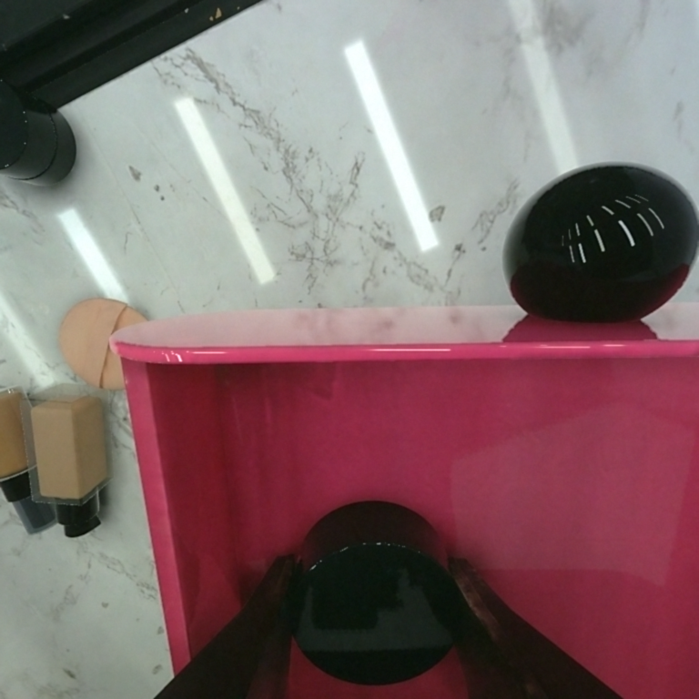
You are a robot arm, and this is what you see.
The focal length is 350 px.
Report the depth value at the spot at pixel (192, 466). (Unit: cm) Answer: 7.6
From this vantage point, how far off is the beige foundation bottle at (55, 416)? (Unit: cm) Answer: 20.7
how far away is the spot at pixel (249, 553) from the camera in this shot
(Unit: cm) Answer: 10.3
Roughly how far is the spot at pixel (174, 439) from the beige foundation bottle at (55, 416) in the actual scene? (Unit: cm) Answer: 19.8
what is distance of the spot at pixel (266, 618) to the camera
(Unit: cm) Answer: 7.5
